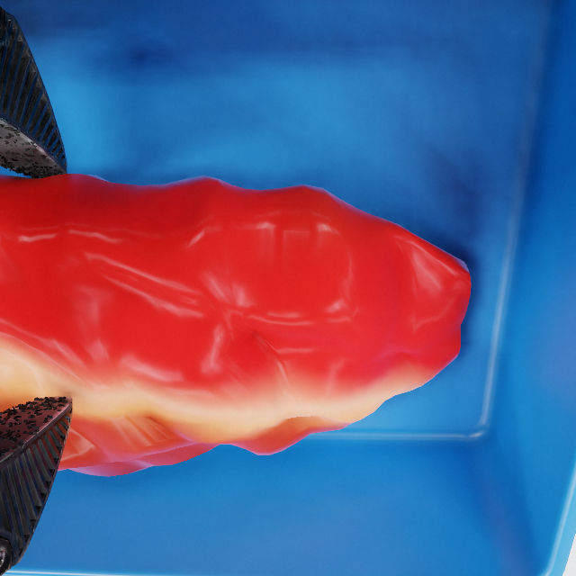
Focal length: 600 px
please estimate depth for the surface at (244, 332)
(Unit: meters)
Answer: about 0.184 m
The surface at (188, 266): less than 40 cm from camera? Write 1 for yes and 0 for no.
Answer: 1
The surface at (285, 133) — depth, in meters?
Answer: about 0.201 m
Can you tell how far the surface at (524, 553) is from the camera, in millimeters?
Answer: about 218 mm
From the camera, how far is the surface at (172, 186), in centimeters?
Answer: about 17.0 cm
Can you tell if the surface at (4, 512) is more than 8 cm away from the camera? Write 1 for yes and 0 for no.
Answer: 1
